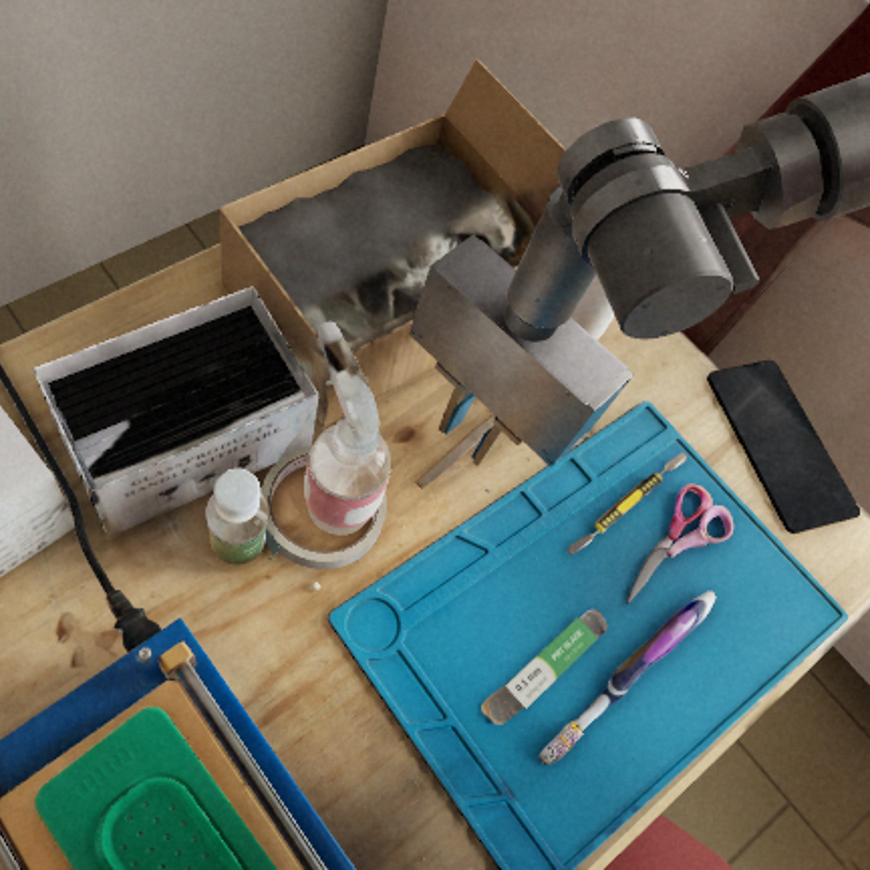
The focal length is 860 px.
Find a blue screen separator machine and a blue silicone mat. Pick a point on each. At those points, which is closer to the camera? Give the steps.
Blue screen separator machine: at (178, 663), depth ≈ 51.1 cm
Blue silicone mat: at (526, 581), depth ≈ 68.6 cm
Depths: 51.1 < 68.6
Closer: blue screen separator machine
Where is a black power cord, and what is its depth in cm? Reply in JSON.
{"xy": [7, 381], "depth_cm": 70.3}
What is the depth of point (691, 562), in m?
0.709
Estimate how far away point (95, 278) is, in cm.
177.0
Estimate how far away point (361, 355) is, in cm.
65.7
